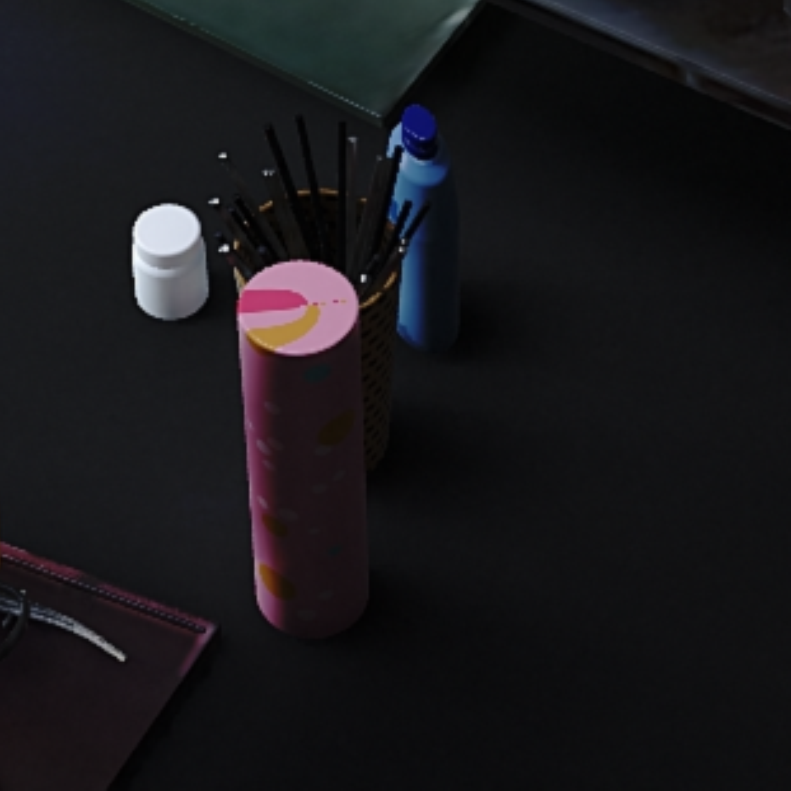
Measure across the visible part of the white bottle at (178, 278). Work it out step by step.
Actual span ≈ 3.4 cm
Endpoints: (135, 283), (207, 276)
Span in pixels = sqrt((207 - 135)^2 + (283 - 276)^2) = 72 px
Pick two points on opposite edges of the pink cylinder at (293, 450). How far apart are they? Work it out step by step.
Actual span ≈ 4.9 cm
Endpoints: (247, 453), (363, 446)
Span in pixels = sqrt((363 - 247)^2 + (453 - 446)^2) = 116 px
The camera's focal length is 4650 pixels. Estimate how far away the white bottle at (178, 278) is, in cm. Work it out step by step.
Depth = focal length * actual span / span in pixels = 4650 * 3.4 / 72 = 219.6 cm
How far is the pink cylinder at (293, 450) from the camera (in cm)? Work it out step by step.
Depth = focal length * actual span / span in pixels = 4650 * 4.9 / 116 = 196.4 cm
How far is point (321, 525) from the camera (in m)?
1.984
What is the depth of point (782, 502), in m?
2.086
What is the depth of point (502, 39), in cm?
227.5
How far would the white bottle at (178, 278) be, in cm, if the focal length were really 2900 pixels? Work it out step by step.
Depth = focal length * actual span / span in pixels = 2900 * 3.4 / 72 = 136.9 cm
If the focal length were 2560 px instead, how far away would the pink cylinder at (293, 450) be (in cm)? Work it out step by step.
Depth = focal length * actual span / span in pixels = 2560 * 4.9 / 116 = 108.1 cm
